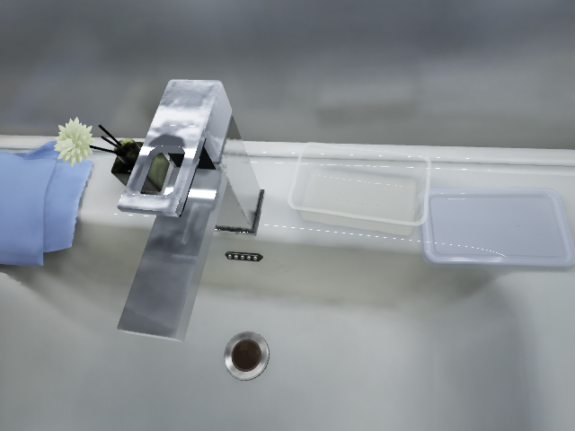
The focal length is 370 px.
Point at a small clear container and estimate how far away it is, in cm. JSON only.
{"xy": [411, 192], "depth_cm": 40.6}
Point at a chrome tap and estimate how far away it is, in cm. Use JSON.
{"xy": [171, 266], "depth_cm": 27.1}
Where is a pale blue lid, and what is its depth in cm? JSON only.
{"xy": [459, 219], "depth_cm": 38.0}
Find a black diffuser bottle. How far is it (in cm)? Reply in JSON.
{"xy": [77, 139], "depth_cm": 34.9}
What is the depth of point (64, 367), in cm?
47.6
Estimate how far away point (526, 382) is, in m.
0.325
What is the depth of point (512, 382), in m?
0.336
